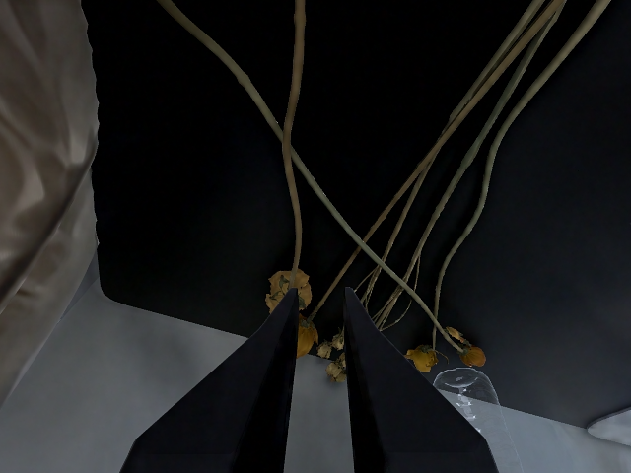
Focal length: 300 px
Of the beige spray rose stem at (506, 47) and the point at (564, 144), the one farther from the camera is the point at (564, 144).
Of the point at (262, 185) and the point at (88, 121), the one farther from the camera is the point at (262, 185).
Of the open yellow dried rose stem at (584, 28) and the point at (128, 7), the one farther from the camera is the point at (128, 7).
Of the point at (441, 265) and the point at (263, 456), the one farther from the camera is the point at (441, 265).
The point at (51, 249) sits 5.7 inches from the camera.
